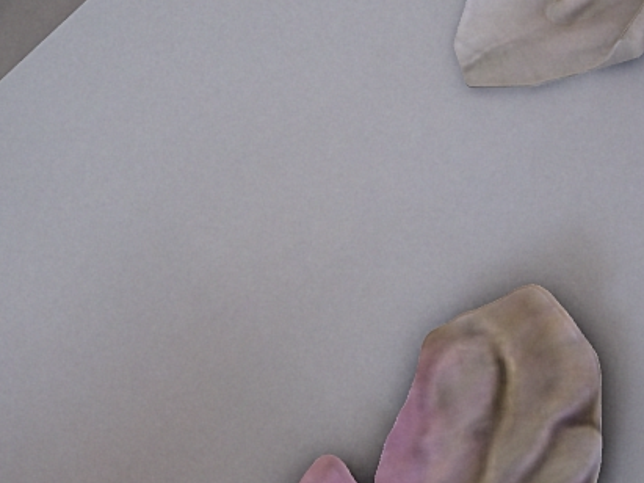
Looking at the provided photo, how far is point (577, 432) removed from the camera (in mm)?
506

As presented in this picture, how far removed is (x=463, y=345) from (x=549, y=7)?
0.633 feet

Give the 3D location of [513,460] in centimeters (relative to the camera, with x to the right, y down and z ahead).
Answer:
(8.0, 9.1, 51.2)

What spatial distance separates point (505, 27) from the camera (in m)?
0.625

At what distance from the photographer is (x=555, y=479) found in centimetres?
50.3

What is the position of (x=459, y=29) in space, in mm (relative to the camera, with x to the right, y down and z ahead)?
(73, -112, 642)

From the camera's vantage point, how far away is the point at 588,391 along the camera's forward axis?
1.682ft

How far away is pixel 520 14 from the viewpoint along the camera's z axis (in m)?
0.626

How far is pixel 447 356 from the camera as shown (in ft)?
1.767

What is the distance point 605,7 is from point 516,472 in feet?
0.798

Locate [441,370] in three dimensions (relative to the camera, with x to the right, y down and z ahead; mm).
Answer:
(53, 57, 541)

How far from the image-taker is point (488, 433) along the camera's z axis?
516mm

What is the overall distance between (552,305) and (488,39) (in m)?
0.162

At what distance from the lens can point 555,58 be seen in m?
0.609

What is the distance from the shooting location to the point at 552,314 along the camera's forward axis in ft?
1.736
